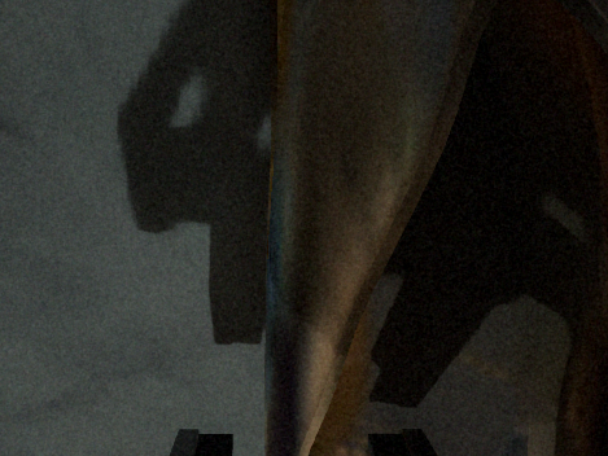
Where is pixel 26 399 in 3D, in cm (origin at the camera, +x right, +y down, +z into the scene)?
(-8.5, 5.3, 21.7)

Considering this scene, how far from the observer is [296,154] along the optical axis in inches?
4.72

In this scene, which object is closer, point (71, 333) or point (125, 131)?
point (125, 131)

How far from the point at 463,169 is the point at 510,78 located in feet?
0.070

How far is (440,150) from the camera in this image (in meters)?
0.084

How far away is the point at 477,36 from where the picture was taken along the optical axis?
0.074 meters

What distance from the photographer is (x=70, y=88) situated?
0.156 m

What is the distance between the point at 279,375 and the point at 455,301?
44mm

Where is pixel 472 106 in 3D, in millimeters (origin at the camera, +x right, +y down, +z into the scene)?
(31, -22, 136)

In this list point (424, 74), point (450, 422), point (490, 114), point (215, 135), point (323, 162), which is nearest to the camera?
point (424, 74)

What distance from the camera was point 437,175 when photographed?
14.6 centimetres

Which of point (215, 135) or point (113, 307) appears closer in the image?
point (215, 135)

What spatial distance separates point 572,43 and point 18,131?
118 millimetres

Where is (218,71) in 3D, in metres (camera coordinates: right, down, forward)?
(-0.018, -0.033, 0.152)

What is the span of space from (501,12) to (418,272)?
0.060 metres

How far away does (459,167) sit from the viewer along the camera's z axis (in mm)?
145

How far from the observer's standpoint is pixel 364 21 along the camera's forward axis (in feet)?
0.300

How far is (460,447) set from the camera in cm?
19.1

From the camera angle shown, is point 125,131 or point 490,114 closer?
point 490,114

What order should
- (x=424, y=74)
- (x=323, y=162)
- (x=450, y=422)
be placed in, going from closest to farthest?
(x=424, y=74) → (x=323, y=162) → (x=450, y=422)

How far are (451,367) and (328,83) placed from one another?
9.7 cm

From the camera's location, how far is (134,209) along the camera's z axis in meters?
0.174

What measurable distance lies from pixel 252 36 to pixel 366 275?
0.222 ft
